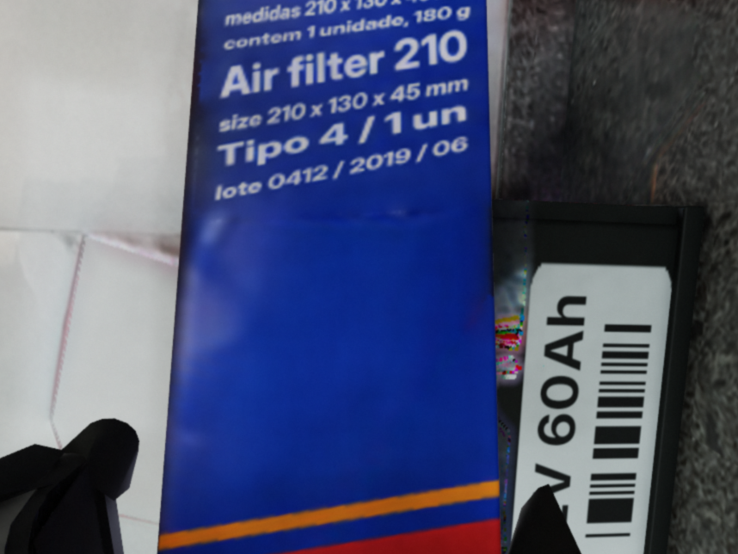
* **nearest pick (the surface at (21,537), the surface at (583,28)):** surface at (21,537)
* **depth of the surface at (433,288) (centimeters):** 10
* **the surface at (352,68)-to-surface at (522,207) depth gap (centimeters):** 17
